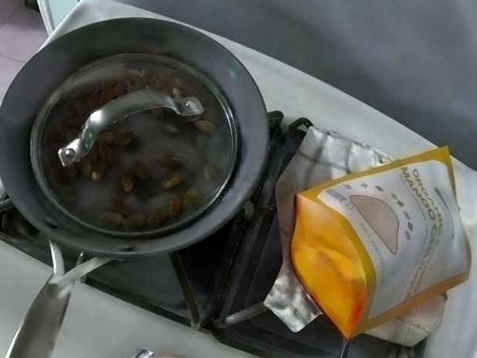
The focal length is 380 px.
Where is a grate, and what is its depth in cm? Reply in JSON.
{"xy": [184, 284], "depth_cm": 28.1}
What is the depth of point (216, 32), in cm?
41.7
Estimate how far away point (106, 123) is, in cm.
25.1
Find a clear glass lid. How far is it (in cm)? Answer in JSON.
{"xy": [131, 178], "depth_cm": 27.5}
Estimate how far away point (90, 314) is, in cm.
30.6
